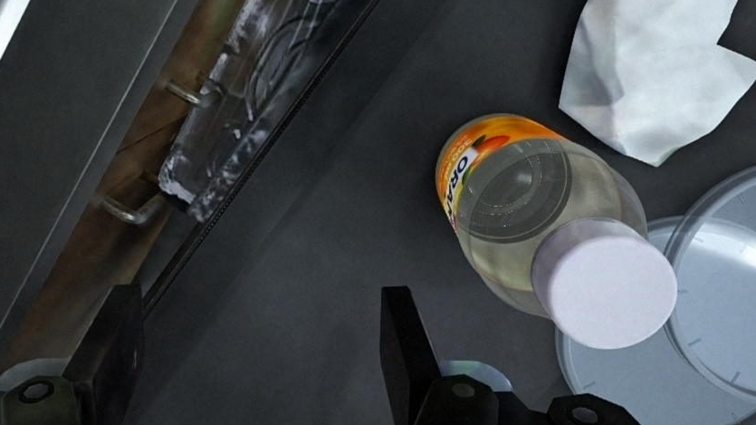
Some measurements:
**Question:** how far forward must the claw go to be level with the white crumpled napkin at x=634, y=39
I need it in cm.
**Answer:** 13.5cm

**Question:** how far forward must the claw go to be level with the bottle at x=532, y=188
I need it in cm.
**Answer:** 5.1cm

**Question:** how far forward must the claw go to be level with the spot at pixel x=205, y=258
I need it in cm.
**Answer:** 16.5cm

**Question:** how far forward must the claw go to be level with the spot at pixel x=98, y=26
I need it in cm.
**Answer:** 14.3cm

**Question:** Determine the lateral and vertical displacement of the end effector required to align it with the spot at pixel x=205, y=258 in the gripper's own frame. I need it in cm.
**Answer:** Left 3.8cm and down 6.6cm

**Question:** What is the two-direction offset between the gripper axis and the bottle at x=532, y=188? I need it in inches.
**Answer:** Right 3.3in and up 0.5in

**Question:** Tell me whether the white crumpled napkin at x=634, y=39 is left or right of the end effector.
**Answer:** Right

